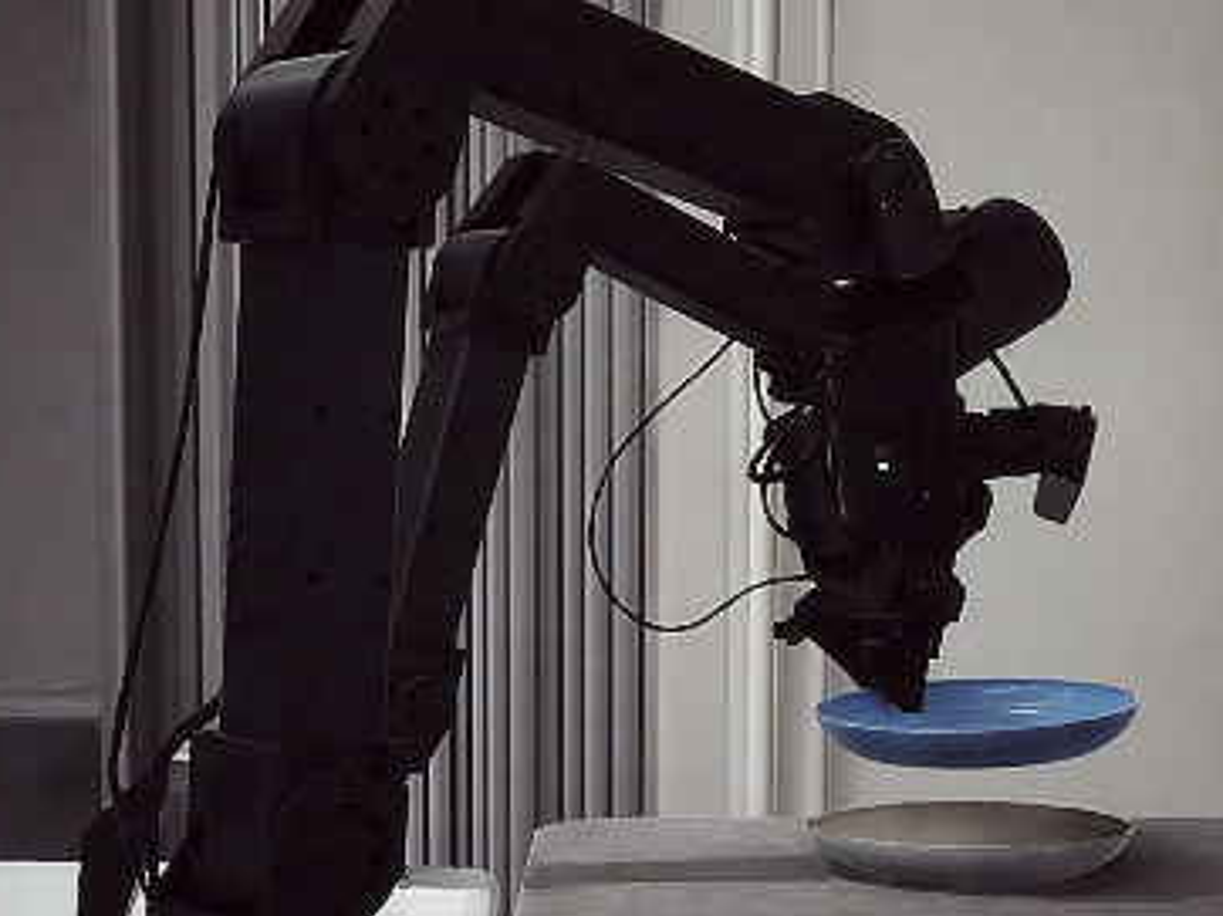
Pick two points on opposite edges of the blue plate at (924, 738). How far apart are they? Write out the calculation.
Actual size: about 18.2 cm
Edge pixels: (820, 725), (1128, 725)
Size in pixels = 1128 - 820 = 308 px
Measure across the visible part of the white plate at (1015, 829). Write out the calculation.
Actual size: about 18.5 cm
Edge pixels: (818, 843), (1128, 843)
Size in pixels = 1128 - 818 = 310 px
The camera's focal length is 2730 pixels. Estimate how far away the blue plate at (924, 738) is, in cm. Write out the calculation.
Distance from the camera = focal length * actual size / size in pixels = 2730 * 18.2 / 308 = 161.3 cm
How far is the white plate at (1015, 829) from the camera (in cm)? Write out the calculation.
Distance from the camera = focal length * actual size / size in pixels = 2730 * 18.5 / 310 = 162.9 cm
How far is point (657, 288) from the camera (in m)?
1.721
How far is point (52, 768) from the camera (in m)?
3.015
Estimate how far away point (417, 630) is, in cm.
162.2
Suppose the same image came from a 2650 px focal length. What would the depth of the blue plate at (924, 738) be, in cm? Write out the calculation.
Distance from the camera = focal length * actual size / size in pixels = 2650 * 18.2 / 308 = 156.6 cm
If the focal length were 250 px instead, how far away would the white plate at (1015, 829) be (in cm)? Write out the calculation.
Distance from the camera = focal length * actual size / size in pixels = 250 * 18.5 / 310 = 14.9 cm
